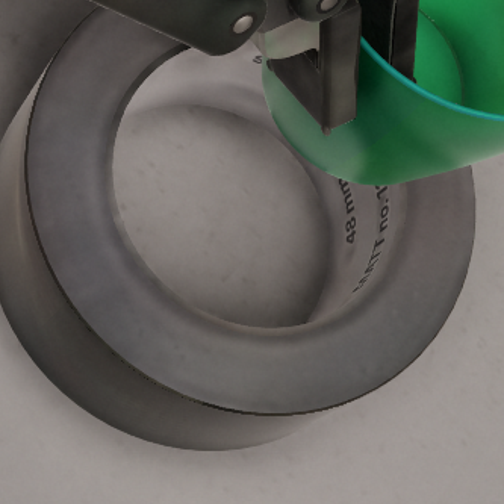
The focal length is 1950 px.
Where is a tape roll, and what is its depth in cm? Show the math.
Position in the image: (379, 255)
Edge pixels: (6, 133), (410, 364)
Apparent size = √((410 − 6)² + (364 − 133)²) = 465 px
Real size ≈ 11.5 cm
Distance from the camera = focal length × real size ÷ apparent size = 1950 × 11.5 ÷ 465 = 48.2 cm
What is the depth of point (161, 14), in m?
0.323
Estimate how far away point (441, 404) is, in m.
0.539
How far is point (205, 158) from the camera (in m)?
0.538
